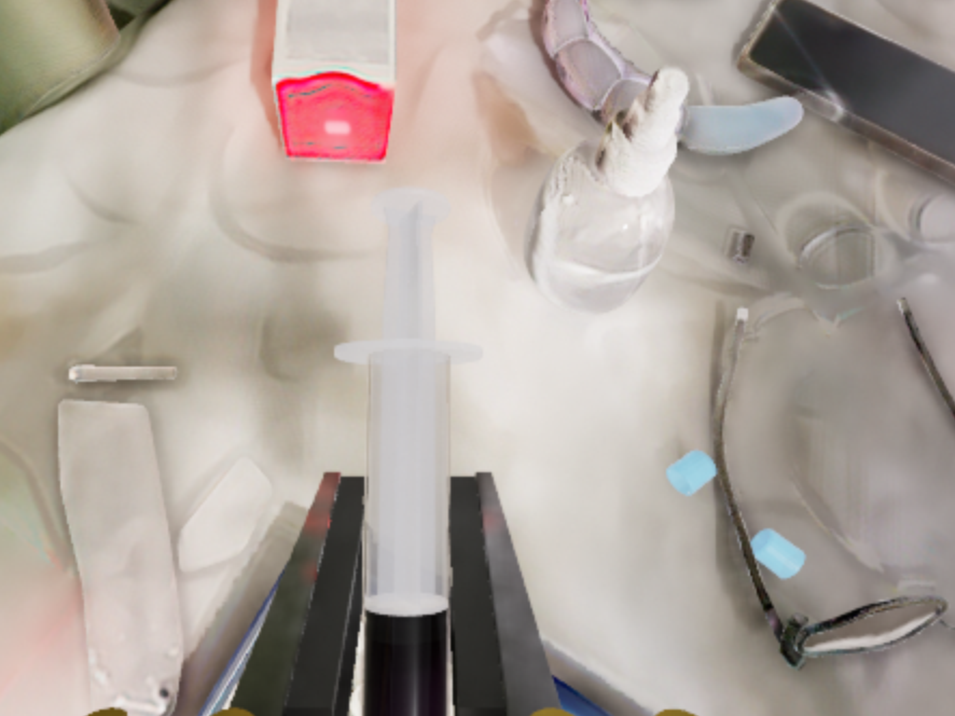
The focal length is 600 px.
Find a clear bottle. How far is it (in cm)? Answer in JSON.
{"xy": [613, 238], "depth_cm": 25.0}
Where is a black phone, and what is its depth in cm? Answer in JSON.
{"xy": [794, 48], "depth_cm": 36.9}
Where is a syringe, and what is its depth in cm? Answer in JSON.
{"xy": [399, 408], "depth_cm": 14.1}
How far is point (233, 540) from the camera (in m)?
0.25
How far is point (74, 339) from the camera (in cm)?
27.6
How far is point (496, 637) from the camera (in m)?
0.11
